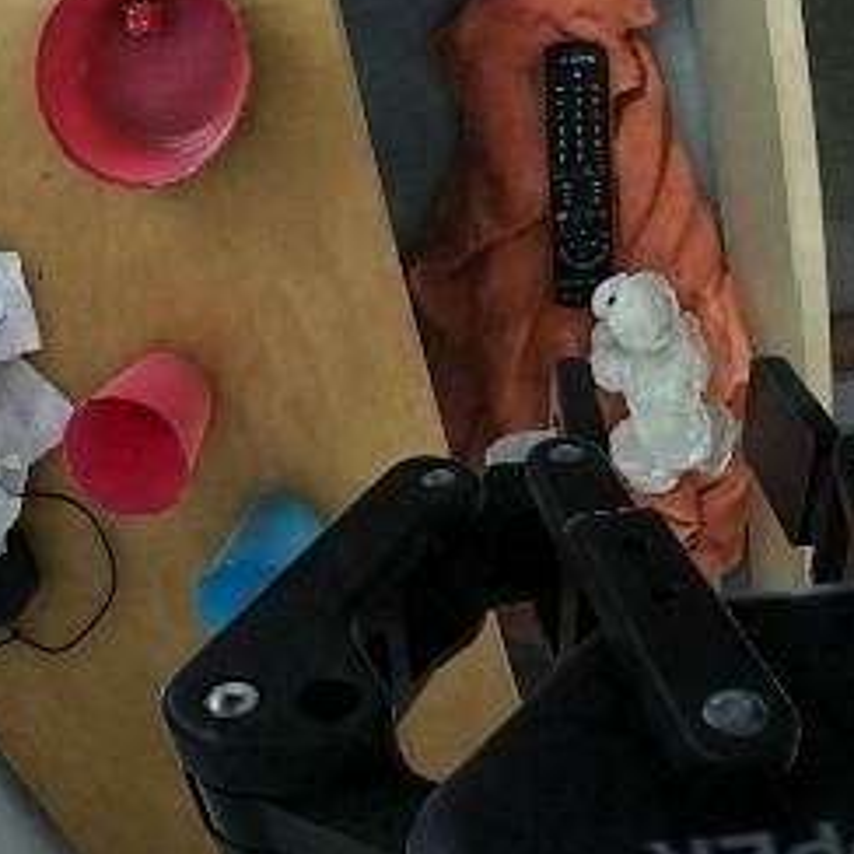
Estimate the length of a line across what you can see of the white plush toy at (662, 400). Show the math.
True span: about 16.0 cm
Endpoints: (630, 276), (682, 473)
Span in the image = sqrt((682 - 630)^2 + (473 - 276)^2) = 204 px
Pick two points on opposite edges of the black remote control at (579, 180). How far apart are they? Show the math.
True span: about 21.5 cm
Endpoints: (574, 39), (584, 307)
Span in the image = sqrt((584 - 574)^2 + (307 - 39)^2) = 268 px
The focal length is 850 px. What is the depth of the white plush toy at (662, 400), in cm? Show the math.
Depth = focal length * true span / span in the image = 850 * 16.0 / 204 = 66.7 cm
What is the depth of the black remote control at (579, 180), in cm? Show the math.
Depth = focal length * true span / span in the image = 850 * 21.5 / 268 = 68.2 cm
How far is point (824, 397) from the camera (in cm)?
58.3
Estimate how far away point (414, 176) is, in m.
0.677
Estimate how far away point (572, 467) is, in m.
0.117
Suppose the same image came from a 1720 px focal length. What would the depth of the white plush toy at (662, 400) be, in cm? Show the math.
Depth = focal length * true span / span in the image = 1720 * 16.0 / 204 = 134.9 cm
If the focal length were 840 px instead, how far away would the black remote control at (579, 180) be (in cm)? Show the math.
Depth = focal length * true span / span in the image = 840 * 21.5 / 268 = 67.4 cm
